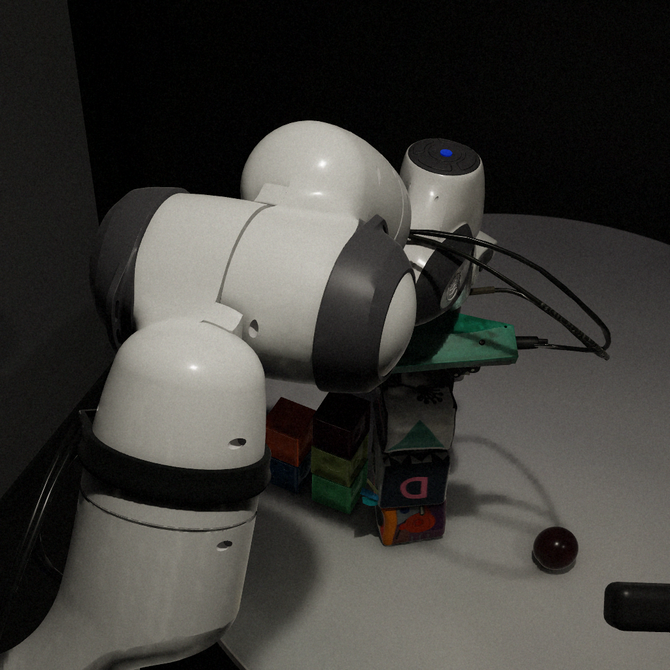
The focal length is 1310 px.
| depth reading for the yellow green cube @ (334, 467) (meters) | 1.62 |
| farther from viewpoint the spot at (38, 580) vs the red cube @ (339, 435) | spot at (38, 580) |
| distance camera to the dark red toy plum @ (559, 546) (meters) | 1.58 |
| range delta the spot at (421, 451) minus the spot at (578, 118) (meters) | -0.60 |
